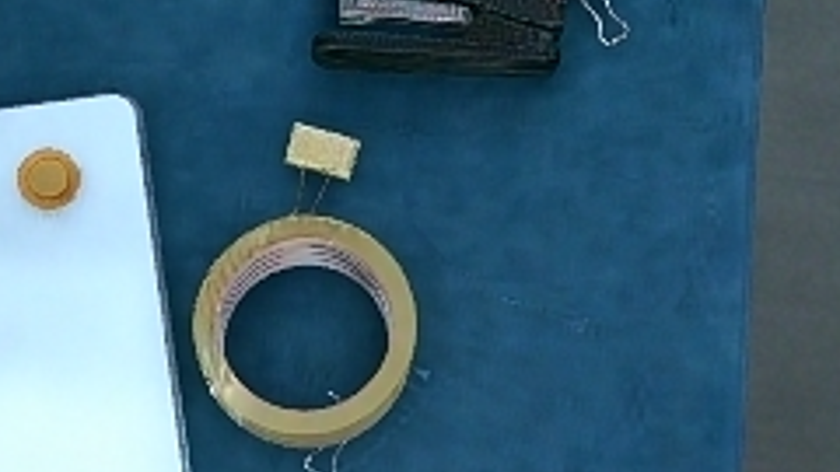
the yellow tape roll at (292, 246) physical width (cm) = 10
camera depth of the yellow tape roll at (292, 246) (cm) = 73
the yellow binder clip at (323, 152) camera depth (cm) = 77
